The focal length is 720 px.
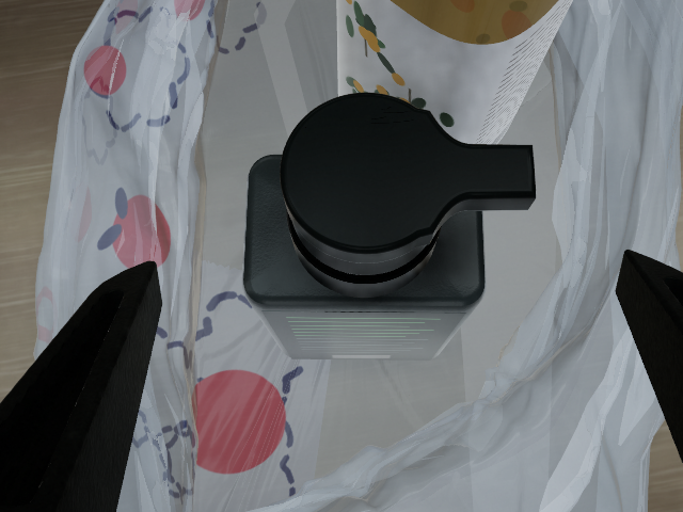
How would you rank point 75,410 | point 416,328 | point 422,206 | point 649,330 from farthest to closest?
point 416,328 → point 422,206 → point 649,330 → point 75,410

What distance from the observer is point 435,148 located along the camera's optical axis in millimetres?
144

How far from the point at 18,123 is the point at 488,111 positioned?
0.19 m

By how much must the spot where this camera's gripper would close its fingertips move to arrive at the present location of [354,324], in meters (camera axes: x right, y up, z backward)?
(-0.005, -0.014, -0.067)

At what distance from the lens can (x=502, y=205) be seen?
0.480 feet

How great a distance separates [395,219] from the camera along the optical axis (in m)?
0.14

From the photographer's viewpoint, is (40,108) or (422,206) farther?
(40,108)

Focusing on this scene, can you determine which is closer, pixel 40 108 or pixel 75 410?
pixel 75 410

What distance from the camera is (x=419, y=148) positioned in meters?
0.14

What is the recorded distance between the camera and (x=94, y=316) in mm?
114

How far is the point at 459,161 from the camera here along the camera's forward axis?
0.471 feet

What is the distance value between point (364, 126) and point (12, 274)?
0.19 m

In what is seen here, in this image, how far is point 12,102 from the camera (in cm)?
29.7

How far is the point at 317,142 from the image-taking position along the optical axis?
145 mm

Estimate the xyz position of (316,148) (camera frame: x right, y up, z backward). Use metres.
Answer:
(-0.005, 0.021, -0.145)

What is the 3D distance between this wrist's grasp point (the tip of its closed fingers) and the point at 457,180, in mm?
29

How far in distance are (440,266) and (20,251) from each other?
7.15 inches

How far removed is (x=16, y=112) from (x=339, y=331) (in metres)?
0.18

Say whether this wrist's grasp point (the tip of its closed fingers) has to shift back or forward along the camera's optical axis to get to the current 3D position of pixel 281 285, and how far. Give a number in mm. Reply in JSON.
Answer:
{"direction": "forward", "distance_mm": 49}

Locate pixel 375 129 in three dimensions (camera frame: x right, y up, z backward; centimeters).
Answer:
(0.7, 2.5, -14.6)

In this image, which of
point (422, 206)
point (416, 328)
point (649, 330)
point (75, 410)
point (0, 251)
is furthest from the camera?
point (0, 251)

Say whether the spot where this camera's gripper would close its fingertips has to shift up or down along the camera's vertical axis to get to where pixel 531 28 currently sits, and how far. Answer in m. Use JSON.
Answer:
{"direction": "up", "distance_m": 0.060}

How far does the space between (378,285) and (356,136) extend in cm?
3.6

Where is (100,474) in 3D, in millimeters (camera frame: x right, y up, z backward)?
(-31, -28, -94)

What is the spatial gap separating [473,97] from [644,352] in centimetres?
10.2

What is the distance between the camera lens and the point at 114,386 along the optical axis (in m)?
0.10

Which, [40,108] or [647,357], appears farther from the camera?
[40,108]
